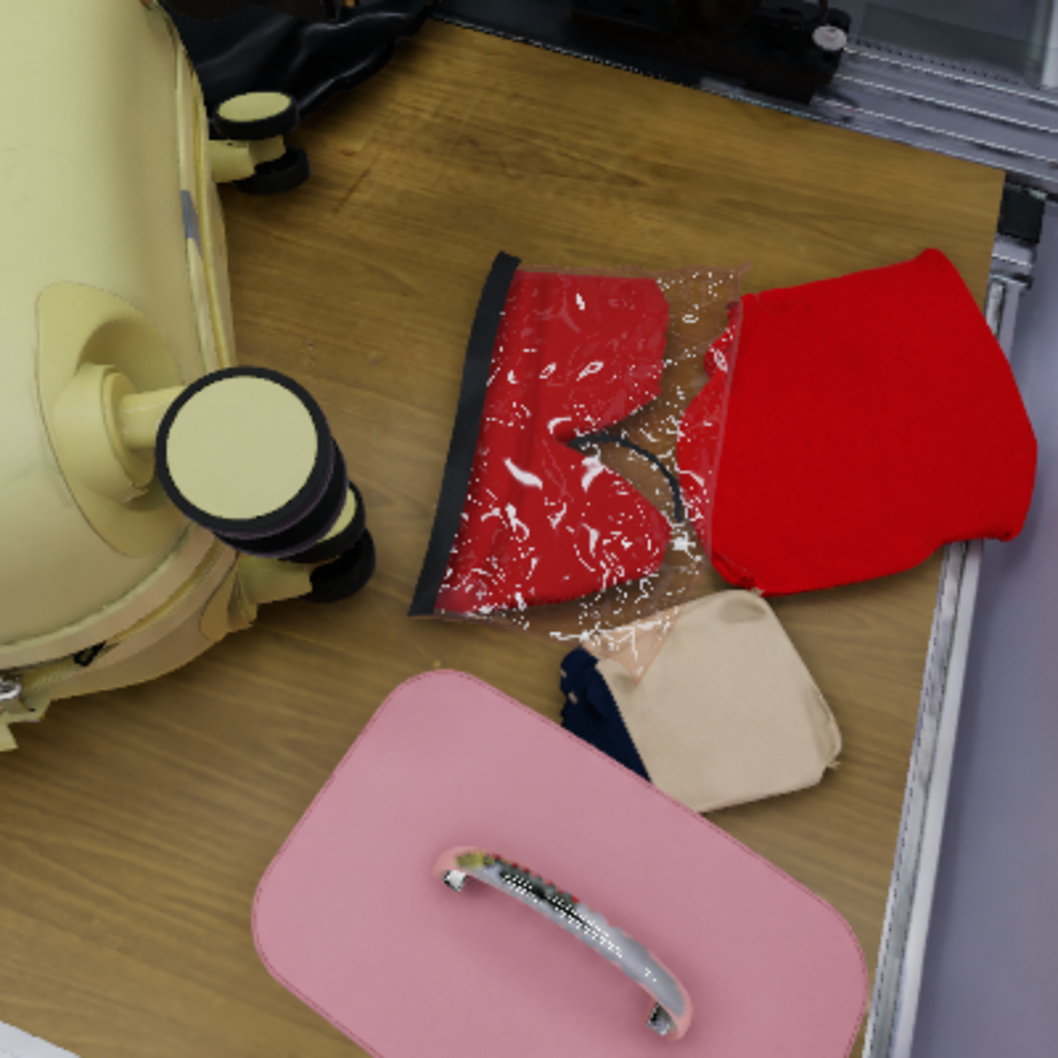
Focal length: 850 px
Is the clear plastic zip bag at x=628, y=358's width bigger than 320 millimetres?
(1) Yes
(2) No
-> (2)
The clear plastic zip bag at x=628, y=358 is how far from the camera?
(1) 212 millimetres
(2) 138 millimetres
(3) 325 millimetres
(4) 498 millimetres
-> (4)
What's the length of the vector from the clear plastic zip bag at x=628, y=358 to the red folded garment at x=900, y=435?
(1) 98 millimetres
(2) 171 millimetres
-> (2)
